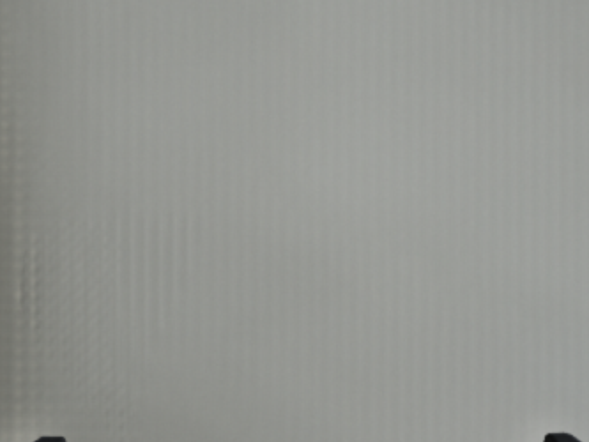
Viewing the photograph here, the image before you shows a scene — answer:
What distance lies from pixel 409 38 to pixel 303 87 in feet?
0.089

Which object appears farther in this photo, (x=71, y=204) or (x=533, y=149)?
(x=533, y=149)

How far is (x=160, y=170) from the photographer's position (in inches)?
6.86

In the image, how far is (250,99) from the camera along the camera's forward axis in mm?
180

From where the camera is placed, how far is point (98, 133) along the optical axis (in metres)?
0.172

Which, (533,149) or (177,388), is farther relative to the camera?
(533,149)

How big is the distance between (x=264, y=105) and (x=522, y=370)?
82mm

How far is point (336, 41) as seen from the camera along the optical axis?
7.34 inches

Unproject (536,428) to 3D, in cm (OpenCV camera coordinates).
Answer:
(5.4, 4.6, 19.3)

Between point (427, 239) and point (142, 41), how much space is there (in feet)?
0.239

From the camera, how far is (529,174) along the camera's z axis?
197mm

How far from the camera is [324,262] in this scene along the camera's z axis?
0.182 meters

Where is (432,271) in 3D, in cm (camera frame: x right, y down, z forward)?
(3.0, 1.1, 18.9)

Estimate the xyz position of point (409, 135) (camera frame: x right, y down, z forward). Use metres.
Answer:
(0.025, -0.019, 0.190)

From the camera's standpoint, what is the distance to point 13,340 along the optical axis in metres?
0.166

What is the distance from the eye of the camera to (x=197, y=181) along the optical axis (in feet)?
0.578

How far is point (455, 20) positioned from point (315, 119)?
4.0cm

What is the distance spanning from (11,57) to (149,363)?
6.5cm

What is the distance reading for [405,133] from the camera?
0.189 meters

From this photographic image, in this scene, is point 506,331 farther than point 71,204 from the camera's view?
Yes

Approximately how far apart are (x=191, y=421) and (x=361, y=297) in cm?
4.3
